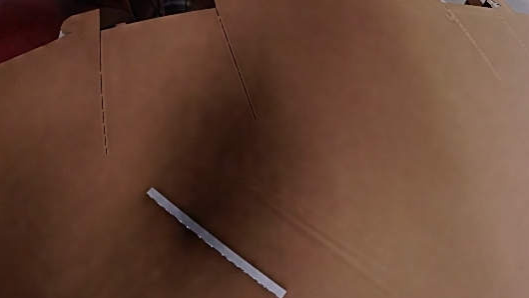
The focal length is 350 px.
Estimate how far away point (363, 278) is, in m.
0.246
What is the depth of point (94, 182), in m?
0.244
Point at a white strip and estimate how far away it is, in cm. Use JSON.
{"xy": [209, 239], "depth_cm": 23.9}
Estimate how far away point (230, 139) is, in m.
0.273
